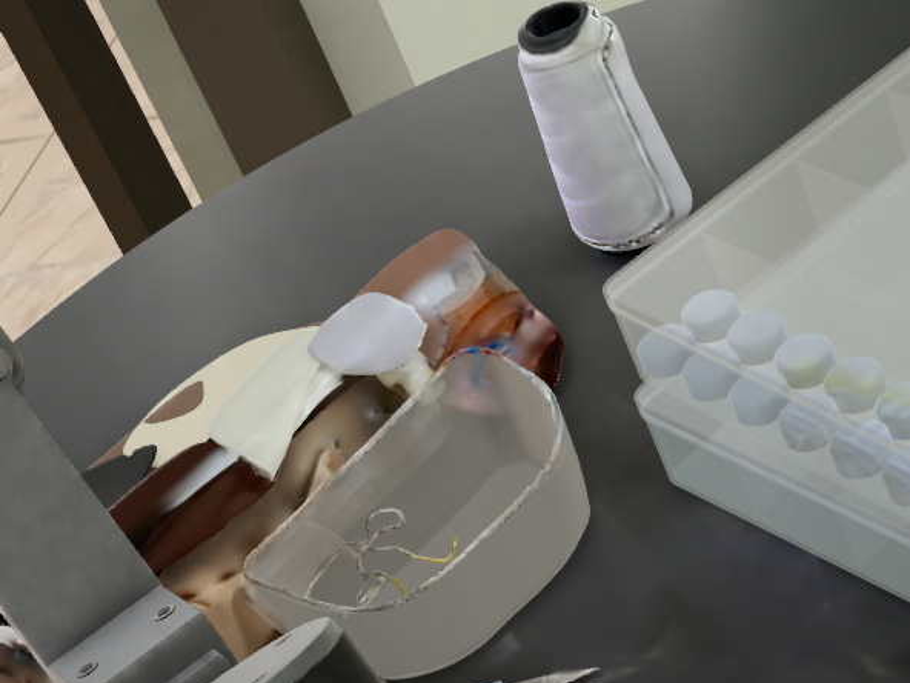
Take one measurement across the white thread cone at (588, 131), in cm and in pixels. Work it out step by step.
Actual size ≈ 4.8 cm
Endpoints: (546, 151), (648, 104)
Size in the image = √((648 - 546)² + (151 - 104)²) = 112 px
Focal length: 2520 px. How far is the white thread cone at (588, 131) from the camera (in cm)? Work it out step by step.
Depth = focal length × actual size / size in the image = 2520 × 4.8 / 112 = 108.0 cm
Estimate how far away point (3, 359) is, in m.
0.540
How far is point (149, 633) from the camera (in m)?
0.520
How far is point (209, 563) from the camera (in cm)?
95.4
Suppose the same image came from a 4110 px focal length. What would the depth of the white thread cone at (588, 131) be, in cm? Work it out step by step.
Depth = focal length × actual size / size in the image = 4110 × 4.8 / 112 = 176.1 cm
